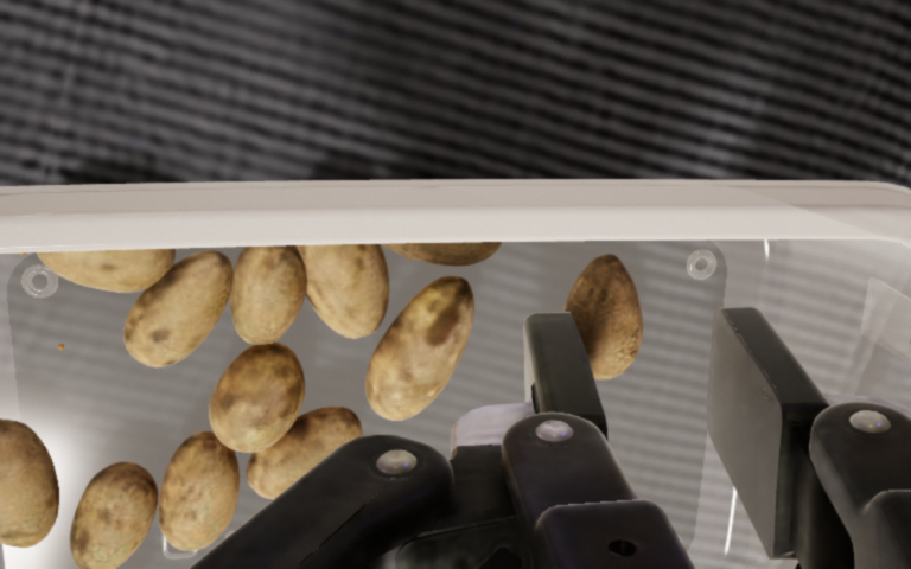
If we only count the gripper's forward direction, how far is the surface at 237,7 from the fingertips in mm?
approximately 7 mm

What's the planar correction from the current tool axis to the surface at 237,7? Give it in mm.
left 60 mm / up 54 mm

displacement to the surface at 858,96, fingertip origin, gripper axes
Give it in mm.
right 38 mm / up 38 mm / forward 23 mm

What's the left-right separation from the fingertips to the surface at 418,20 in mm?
left 34 mm

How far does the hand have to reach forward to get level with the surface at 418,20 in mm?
approximately 12 mm

